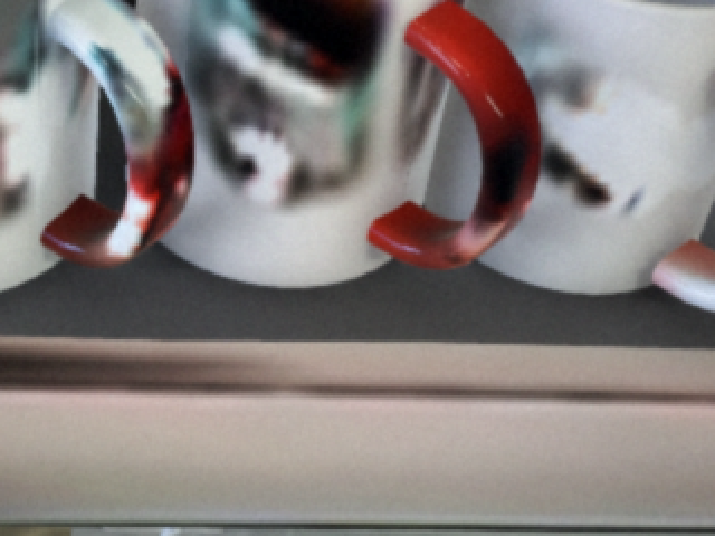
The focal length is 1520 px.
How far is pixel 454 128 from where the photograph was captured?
1.299 feet

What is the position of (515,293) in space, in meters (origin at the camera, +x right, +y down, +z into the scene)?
(0.042, 0.007, 0.402)

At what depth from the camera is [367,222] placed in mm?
382

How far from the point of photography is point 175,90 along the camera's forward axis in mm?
337

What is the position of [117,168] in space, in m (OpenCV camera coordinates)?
(-0.066, -0.027, 0.416)

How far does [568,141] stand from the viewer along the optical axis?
0.37m

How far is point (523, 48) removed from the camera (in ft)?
1.19

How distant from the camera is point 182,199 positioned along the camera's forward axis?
35.3cm

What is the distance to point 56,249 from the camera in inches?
14.53

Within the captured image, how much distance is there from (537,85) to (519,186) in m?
0.03

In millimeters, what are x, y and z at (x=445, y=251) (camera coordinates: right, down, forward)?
(21, -4, 368)

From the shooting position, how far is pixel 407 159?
0.38 m

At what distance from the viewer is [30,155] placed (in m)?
0.35
